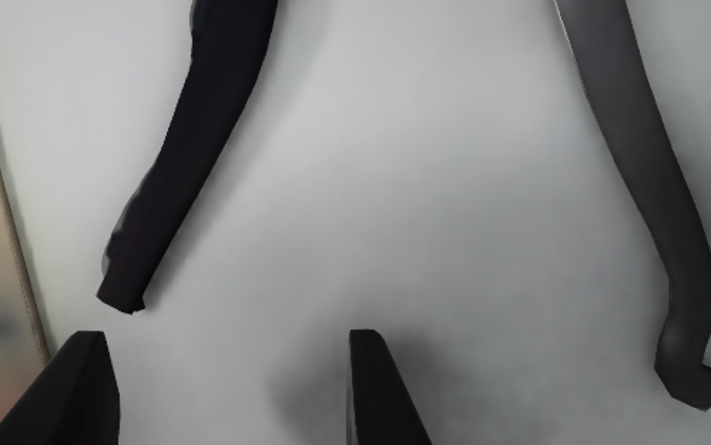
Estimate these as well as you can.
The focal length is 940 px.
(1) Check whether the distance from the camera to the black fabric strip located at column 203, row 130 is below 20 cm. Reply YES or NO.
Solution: YES
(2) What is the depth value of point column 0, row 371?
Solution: approx. 11.9 cm
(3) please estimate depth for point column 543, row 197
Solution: approx. 11.4 cm
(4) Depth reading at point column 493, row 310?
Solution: approx. 11.7 cm
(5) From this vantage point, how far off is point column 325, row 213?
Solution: approx. 11.5 cm
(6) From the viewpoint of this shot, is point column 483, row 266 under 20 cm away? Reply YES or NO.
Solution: YES
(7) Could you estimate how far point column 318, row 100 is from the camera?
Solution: approx. 11.1 cm
